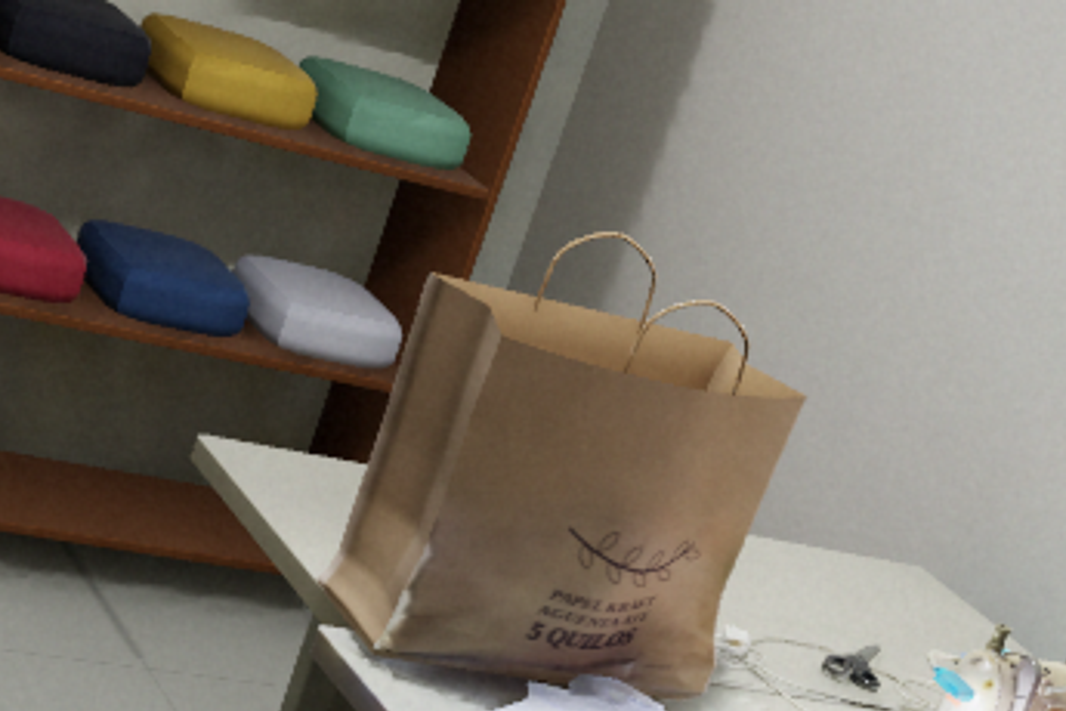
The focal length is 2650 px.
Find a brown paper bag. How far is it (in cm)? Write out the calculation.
Location: (495, 493)
Endpoints: (386, 407), (750, 529)
Size in pixels = sqrt((750 - 386)^2 + (529 - 407)^2) = 384 px
True size ≈ 43.0 cm
Depth = focal length * true size / size in pixels = 2650 * 43.0 / 384 = 296.7 cm
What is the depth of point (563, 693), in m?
2.87
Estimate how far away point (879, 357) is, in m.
4.39
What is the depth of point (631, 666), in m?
2.97
